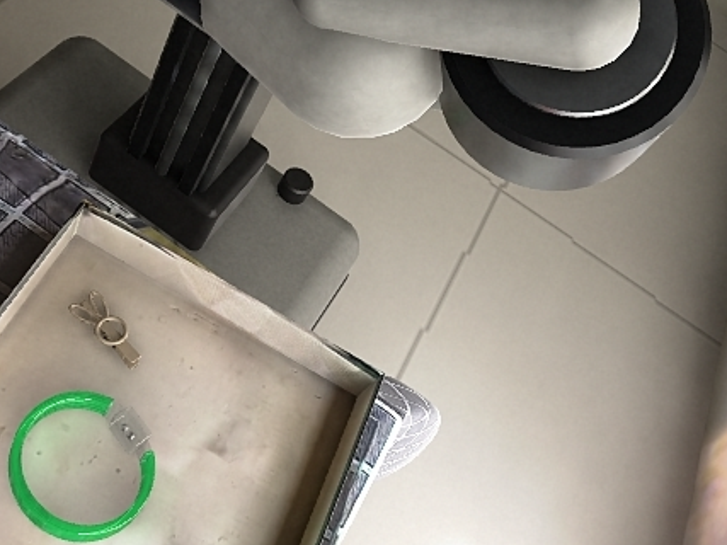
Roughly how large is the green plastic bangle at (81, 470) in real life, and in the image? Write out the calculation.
Real size ≈ 7.7 cm
Opposite edges: (81, 392), (81, 541)
Size in pixels = 541 - 392 = 149 px
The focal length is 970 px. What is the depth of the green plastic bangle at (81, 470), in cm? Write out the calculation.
Distance from the camera = focal length * real size / size in pixels = 970 * 7.7 / 149 = 50.1 cm
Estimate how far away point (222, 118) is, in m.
0.952
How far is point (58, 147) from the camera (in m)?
1.127
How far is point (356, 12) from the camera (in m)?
0.306
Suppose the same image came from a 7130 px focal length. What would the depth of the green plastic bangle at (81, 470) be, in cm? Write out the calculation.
Distance from the camera = focal length * real size / size in pixels = 7130 * 7.7 / 149 = 368.5 cm
